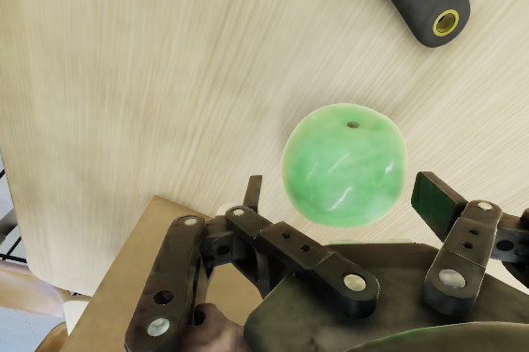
**need width of the green apple at column 340, row 164
Tell me briefly.**
roughly 0.071 m

**What's the depth of the green apple at column 340, row 164 in this frame? Tell me briefly.**
Roughly 0.139 m.

